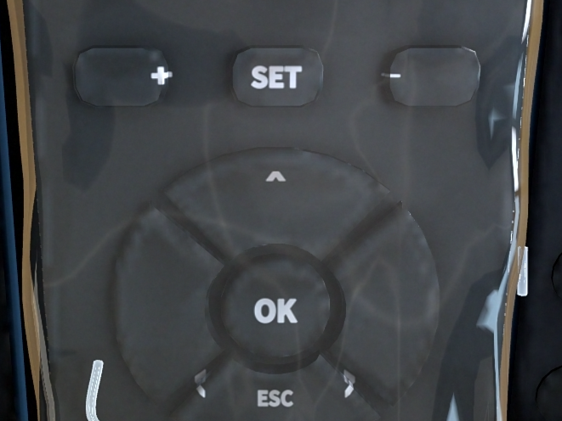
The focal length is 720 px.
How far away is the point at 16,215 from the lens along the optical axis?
0.335 ft

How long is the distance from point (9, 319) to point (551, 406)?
0.233 feet

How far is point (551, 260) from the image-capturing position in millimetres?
90

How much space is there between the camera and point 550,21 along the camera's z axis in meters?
0.083

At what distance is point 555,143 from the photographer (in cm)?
8.6

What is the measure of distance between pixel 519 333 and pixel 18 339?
0.216 ft

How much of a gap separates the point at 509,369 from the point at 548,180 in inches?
1.02

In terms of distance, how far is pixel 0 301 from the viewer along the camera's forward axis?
0.088m

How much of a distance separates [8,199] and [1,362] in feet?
0.069

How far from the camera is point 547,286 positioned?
9.1cm

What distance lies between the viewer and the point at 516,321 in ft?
0.305

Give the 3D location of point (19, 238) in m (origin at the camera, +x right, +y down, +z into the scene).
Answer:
(-0.038, 0.004, 0.103)

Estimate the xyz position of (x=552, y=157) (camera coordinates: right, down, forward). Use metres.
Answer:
(0.032, -0.006, 0.087)

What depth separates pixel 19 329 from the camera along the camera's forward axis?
0.313 feet

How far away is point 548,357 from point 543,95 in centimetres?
3.4

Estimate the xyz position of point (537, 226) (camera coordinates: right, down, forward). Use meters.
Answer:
(0.032, 0.002, 0.089)

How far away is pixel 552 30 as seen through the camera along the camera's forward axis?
0.083 meters

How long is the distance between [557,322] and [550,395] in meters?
0.010
